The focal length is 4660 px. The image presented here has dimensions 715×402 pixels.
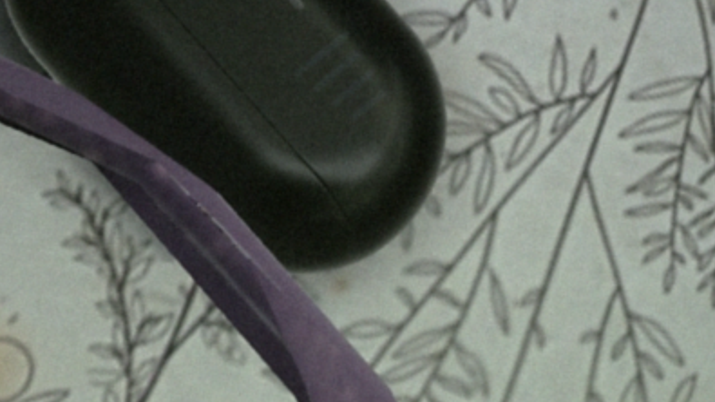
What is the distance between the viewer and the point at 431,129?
1.989 feet

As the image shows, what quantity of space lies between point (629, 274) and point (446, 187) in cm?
2.7

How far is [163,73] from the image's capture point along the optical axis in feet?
1.966

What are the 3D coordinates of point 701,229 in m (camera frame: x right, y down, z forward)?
(0.047, 0.004, 0.630)

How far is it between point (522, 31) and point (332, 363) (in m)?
0.363

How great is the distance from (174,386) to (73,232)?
0.025 metres

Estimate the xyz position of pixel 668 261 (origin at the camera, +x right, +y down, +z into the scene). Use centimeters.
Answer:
(4.2, 0.8, 62.8)

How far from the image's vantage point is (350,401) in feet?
0.884

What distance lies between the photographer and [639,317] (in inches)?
24.63

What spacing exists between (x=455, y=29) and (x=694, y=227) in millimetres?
42

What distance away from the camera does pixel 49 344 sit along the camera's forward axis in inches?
24.12

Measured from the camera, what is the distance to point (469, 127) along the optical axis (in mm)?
629

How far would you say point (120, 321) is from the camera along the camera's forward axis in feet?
2.017

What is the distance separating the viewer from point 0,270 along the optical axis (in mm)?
614

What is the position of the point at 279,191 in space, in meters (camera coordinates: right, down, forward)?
(-0.010, -0.001, 0.598)

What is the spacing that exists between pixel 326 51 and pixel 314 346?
33.0cm

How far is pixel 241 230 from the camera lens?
288 millimetres
